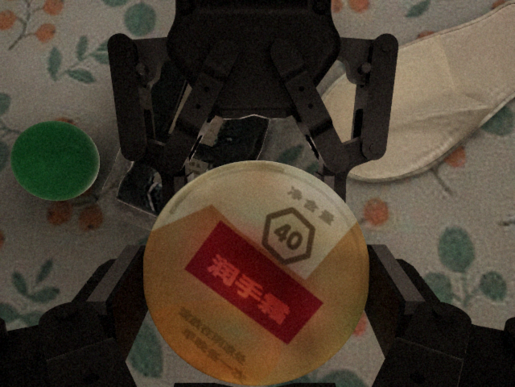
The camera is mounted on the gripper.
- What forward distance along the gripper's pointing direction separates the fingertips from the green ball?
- roughly 154 mm
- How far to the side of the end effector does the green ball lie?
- 133 mm to the left
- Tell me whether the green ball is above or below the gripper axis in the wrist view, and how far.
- 3 mm up
